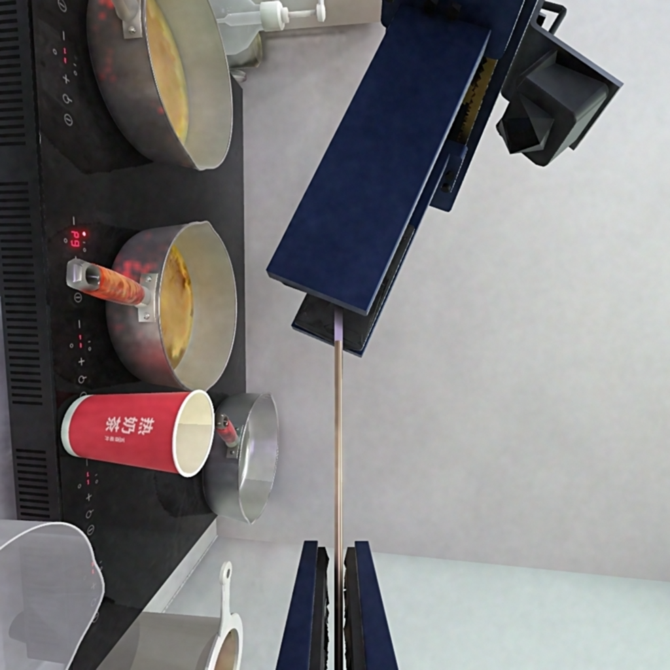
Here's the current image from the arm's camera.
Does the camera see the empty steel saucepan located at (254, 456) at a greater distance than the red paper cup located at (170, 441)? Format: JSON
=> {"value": true}
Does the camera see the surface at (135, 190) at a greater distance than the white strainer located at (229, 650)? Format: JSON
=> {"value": false}
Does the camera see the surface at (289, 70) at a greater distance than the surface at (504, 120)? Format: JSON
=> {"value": true}
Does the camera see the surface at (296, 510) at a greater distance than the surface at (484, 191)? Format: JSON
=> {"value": true}
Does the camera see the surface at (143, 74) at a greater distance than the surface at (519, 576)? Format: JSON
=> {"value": false}
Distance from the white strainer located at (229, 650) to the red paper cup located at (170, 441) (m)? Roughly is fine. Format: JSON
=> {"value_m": 0.45}
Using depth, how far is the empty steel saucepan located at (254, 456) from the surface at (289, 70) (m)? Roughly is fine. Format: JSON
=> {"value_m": 0.85}
